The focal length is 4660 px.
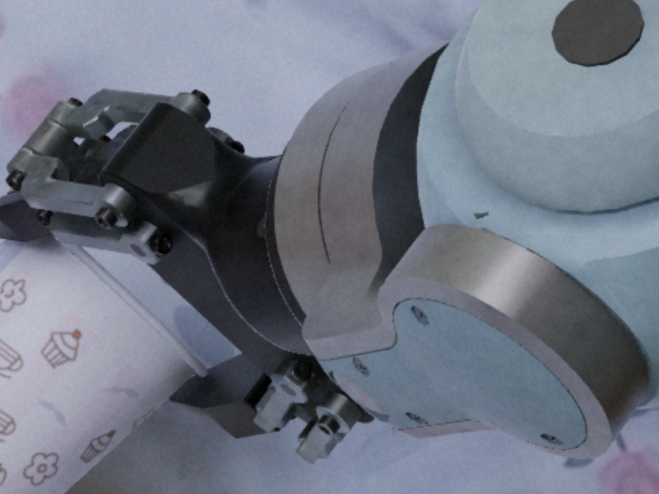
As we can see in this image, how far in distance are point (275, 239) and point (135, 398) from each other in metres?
0.17

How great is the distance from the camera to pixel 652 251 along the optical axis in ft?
3.05

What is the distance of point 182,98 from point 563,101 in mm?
224

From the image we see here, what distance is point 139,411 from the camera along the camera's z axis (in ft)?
4.02

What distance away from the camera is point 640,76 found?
36.56 inches

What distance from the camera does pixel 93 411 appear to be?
3.983 ft

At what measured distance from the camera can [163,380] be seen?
48.12 inches

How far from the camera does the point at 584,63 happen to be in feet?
3.06

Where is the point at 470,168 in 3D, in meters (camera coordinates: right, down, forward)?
(0.029, -0.016, 0.952)

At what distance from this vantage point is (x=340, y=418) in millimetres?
1146

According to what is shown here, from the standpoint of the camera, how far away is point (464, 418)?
98.3cm

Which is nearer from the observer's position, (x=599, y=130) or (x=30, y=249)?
(x=599, y=130)

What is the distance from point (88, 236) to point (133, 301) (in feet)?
0.19

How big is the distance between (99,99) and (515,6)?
0.780 feet

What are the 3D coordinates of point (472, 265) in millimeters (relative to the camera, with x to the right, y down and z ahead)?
(29, 4, 937)

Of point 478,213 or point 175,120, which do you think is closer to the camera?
point 478,213

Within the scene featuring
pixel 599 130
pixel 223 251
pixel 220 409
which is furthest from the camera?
pixel 220 409
